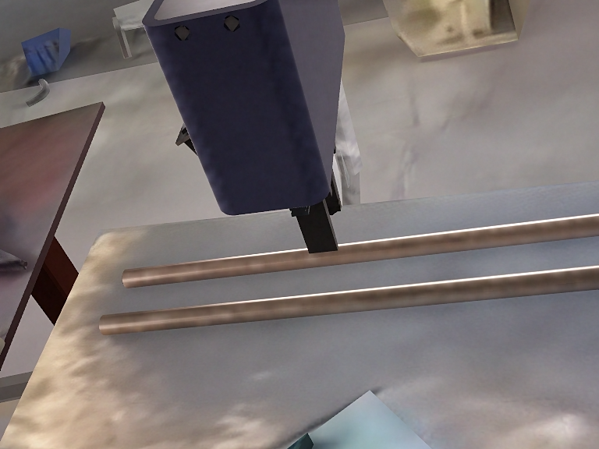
Prompt: I'm trying to figure out if the point at [264, 270] or the point at [398, 433] is closer to the camera. Which? Reply in plain English.
Response: Of the point at [264, 270] and the point at [398, 433], the one in front from the camera's view is the point at [398, 433].

Prompt: Give me the range from the camera to the point at [252, 160]. Reply in plain English.
Response: The point at [252, 160] is at a depth of 248mm.

Prompt: From the camera, how far is the point at [243, 163]? Reply in plain English.
Response: The distance from the camera to the point at [243, 163] comes out to 250mm.

